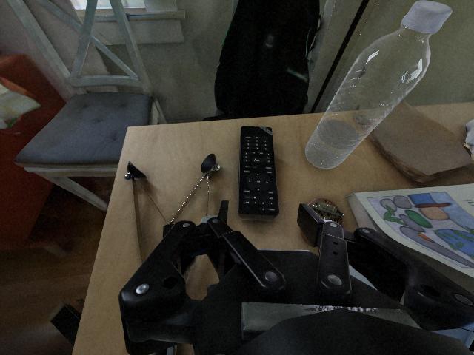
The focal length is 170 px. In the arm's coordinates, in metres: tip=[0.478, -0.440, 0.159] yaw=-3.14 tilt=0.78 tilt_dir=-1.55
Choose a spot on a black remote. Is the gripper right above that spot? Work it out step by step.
Black remote: at (261, 165)
Where the gripper would land: (253, 227)
Offset right in the picture ≈ 0.012 m
Offset up in the picture ≈ 0.088 m
Picture right, in the arm's axes = (cos(yaw), sin(yaw)) = (cos(-3.14), sin(-3.14)) = (-1.000, -0.002)
Picture up, in the arm's axes = (-sin(yaw), cos(yaw)) = (0.002, -1.000)
Move = offset right × picture right + offset up × picture up = 0.012 × (-1.000, -0.002) + 0.088 × (0.002, -1.000) = (-0.012, -0.088) m
Target = tip + move = (0.478, -0.440) + (-0.012, -0.088) = (0.466, -0.528) m
Distance to move = √((-0.012)² + (-0.088)²) = 0.089 m
Lined up (within 0.02 m)? 0.089 ≥ 0.02, so no
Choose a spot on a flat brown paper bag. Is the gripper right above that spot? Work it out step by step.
Flat brown paper bag: at (429, 144)
Where the gripper would land: (253, 227)
Offset right in the picture ≈ 0.297 m
Offset up in the picture ≈ 0.142 m
Picture right, in the arm's axes = (cos(yaw), sin(yaw)) = (cos(-3.14), sin(-3.14)) = (-1.000, -0.002)
Picture up, in the arm's axes = (-sin(yaw), cos(yaw)) = (0.002, -1.000)
Move = offset right × picture right + offset up × picture up = 0.297 × (-1.000, -0.002) + 0.142 × (0.002, -1.000) = (-0.297, -0.143) m
Target = tip + move = (0.478, -0.440) + (-0.297, -0.143) = (0.181, -0.583) m
Distance to move = √((-0.297)² + (-0.143)²) = 0.330 m
Lined up (within 0.02 m)? 0.330 ≥ 0.02, so no
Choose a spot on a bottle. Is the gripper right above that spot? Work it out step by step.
Bottle: at (399, 75)
Where the gripper would land: (253, 227)
Offset right in the picture ≈ 0.116 m
Offset up in the picture ≈ 0.101 m
Picture right, in the arm's axes = (cos(yaw), sin(yaw)) = (cos(-3.14), sin(-3.14)) = (-1.000, -0.002)
Picture up, in the arm's axes = (-sin(yaw), cos(yaw)) = (0.002, -1.000)
Move = offset right × picture right + offset up × picture up = 0.116 × (-1.000, -0.002) + 0.101 × (0.002, -1.000) = (-0.116, -0.101) m
Target = tip + move = (0.478, -0.440) + (-0.116, -0.101) = (0.362, -0.541) m
Distance to move = √((-0.116)² + (-0.101)²) = 0.154 m
Lined up (within 0.02 m)? 0.154 ≥ 0.02, so no
